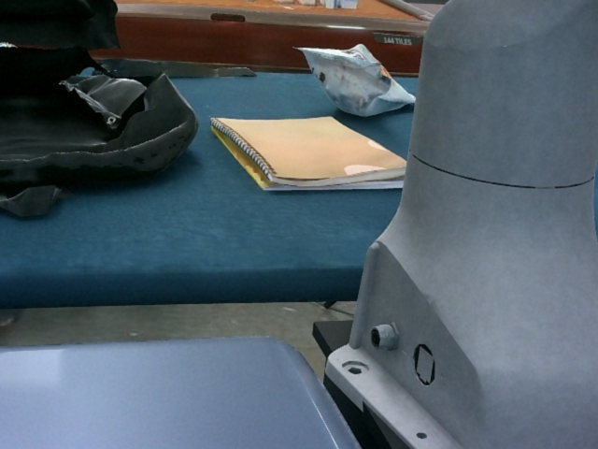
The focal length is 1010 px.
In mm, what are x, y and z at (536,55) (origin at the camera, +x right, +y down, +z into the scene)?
(124, -88, 530)

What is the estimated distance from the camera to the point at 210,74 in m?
1.406

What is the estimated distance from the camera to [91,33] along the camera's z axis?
3.337 ft

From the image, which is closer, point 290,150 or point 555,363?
point 555,363

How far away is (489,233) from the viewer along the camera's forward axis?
0.558 meters

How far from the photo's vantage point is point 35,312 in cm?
234.1

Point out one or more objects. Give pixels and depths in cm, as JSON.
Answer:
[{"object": "tan spiral notebook", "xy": [334, 155], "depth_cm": 103.4}, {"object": "white snack bag", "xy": [360, 69], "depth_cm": 119.1}]

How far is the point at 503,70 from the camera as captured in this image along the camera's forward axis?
1.756ft

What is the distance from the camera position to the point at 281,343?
0.603 m

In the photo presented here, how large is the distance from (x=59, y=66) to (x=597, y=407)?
0.693 meters

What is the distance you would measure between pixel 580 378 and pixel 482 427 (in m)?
0.057

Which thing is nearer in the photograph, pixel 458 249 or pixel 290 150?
pixel 458 249

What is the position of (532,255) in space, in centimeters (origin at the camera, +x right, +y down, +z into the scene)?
(12.7, 1.7, 55.4)

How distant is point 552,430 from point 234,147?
2.016 feet

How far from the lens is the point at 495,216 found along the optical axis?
55.8 centimetres

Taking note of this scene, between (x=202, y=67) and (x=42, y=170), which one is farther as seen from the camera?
(x=202, y=67)

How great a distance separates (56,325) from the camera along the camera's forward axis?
2293mm

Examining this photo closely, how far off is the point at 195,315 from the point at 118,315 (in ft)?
0.594
